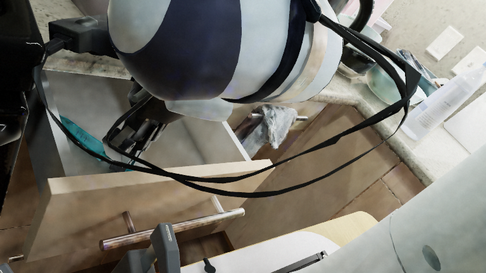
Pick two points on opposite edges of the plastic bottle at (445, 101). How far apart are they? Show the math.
True span ~ 6.7 cm
Edge pixels: (436, 90), (454, 111)
Span in pixels = sqrt((454 - 436)**2 + (111 - 90)**2) = 28 px
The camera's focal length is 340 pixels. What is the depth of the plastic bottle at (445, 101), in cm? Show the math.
Depth = focal length * true span / span in pixels = 340 * 6.7 / 28 = 81.4 cm
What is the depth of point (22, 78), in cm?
28.3
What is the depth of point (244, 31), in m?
0.188
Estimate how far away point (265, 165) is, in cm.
50.7
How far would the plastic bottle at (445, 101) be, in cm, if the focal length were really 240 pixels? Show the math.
Depth = focal length * true span / span in pixels = 240 * 6.7 / 28 = 57.4 cm
